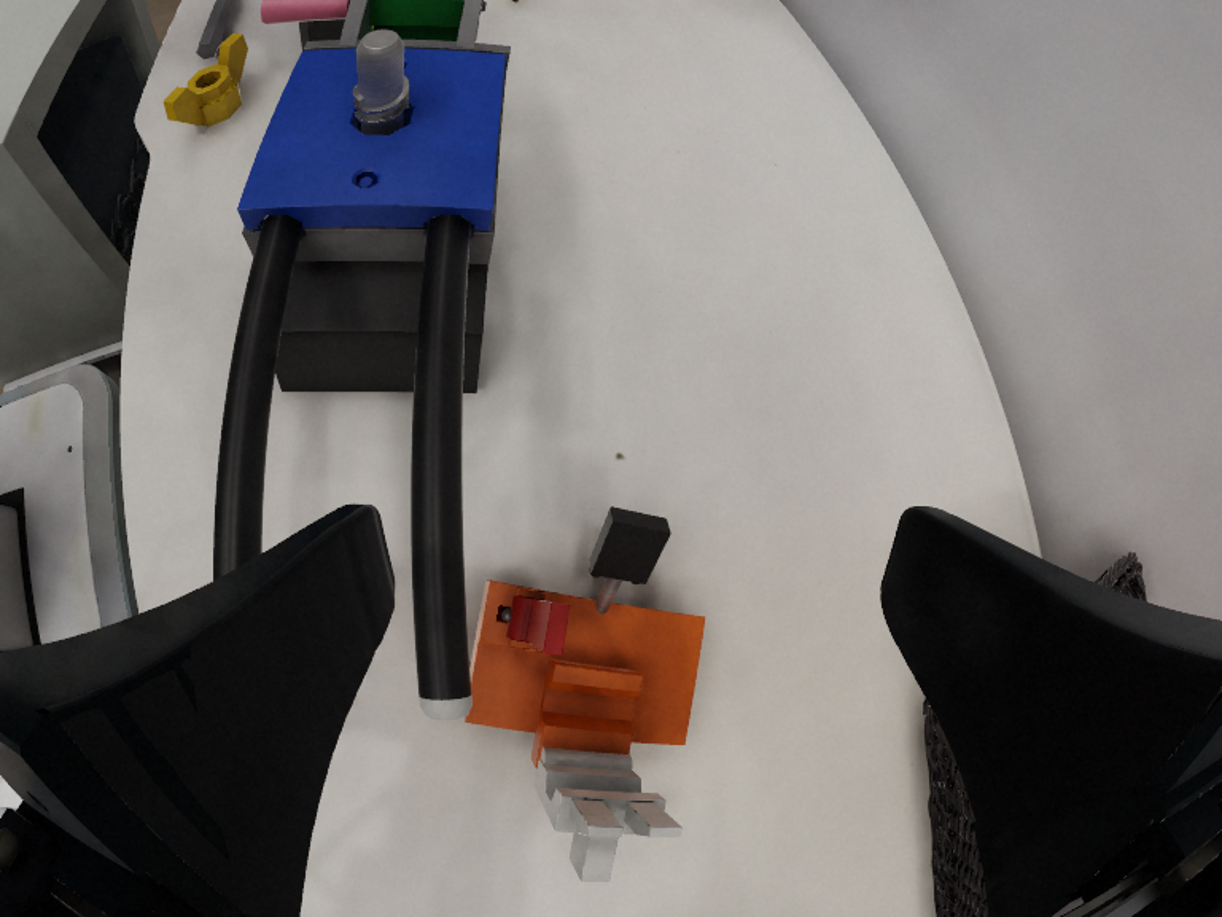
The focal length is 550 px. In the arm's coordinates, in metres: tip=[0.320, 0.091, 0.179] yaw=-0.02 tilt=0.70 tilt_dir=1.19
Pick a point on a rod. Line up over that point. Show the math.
Rod: at (444, 559)
Where the gripper would land: (528, 573)
Offset right in the image: about -0.035 m
Offset up in the image: about 0.000 m
Image right, in the arm's axes = (cos(yaw), sin(yaw)) = (cos(-0.02), sin(-0.02)) = (1.000, -0.020)
Image up, in the arm's axes = (-sin(yaw), cos(yaw)) = (0.020, 1.000)
Move = offset right * image right + offset up * image up = -0.035 * (1.000, -0.020) + 0.000 * (0.020, 1.000) = (-0.035, 0.001) m
Goal = tip + move = (0.320, 0.091) + (-0.035, 0.001) = (0.285, 0.092) m
Distance to move = sqrt((-0.035)^2 + 0.001^2) = 0.035 m
Already lined up (within 0.02 m)? 0.035 >= 0.02, so no
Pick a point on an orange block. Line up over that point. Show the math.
Orange block: at (587, 663)
Where the gripper would land: (528, 573)
Offset right in the image: about 0.021 m
Offset up in the image: about -0.037 m
Image right, in the arm's axes = (cos(yaw), sin(yaw)) = (cos(-0.02), sin(-0.02)) = (1.000, -0.020)
Image up, in the arm's axes = (-sin(yaw), cos(yaw)) = (0.020, 1.000)
Move = offset right * image right + offset up * image up = 0.021 * (1.000, -0.020) + (-0.037) * (0.020, 1.000) = (0.020, -0.037) m
Goal = tip + move = (0.320, 0.091) + (0.020, -0.037) = (0.340, 0.054) m
Distance to move = sqrt(0.020^2 + (-0.037)^2) = 0.042 m
Already lined up (within 0.02 m)? 0.042 >= 0.02, so no
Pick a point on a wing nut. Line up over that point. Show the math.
Wing nut: at (186, 105)
Where the gripper would land: (528, 573)
Offset right in the image: about -0.226 m
Offset up in the image: about 0.237 m
Image right, in the arm's axes = (cos(yaw), sin(yaw)) = (cos(-0.02), sin(-0.02)) = (1.000, -0.020)
Image up, in the arm's axes = (-sin(yaw), cos(yaw)) = (0.020, 1.000)
Move = offset right * image right + offset up * image up = -0.226 * (1.000, -0.020) + 0.237 * (0.020, 1.000) = (-0.221, 0.242) m
Goal = tip + move = (0.320, 0.091) + (-0.221, 0.242) = (0.099, 0.333) m
Distance to move = sqrt((-0.221)^2 + 0.242^2) = 0.328 m
Already lined up (within 0.02 m)? 0.328 >= 0.02, so no
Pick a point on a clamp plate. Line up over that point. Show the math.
Clamp plate: at (326, 164)
Where the gripper would land: (528, 573)
Offset right in the image: about -0.092 m
Offset up in the image: about 0.124 m
Image right, in the arm's axes = (cos(yaw), sin(yaw)) = (cos(-0.02), sin(-0.02)) = (1.000, -0.020)
Image up, in the arm's axes = (-sin(yaw), cos(yaw)) = (0.020, 1.000)
Move = offset right * image right + offset up * image up = -0.092 * (1.000, -0.020) + 0.124 * (0.020, 1.000) = (-0.090, 0.126) m
Goal = tip + move = (0.320, 0.091) + (-0.090, 0.126) = (0.230, 0.217) m
Distance to move = sqrt((-0.090)^2 + 0.126^2) = 0.155 m
Already lined up (within 0.02 m)? 0.155 >= 0.02, so no
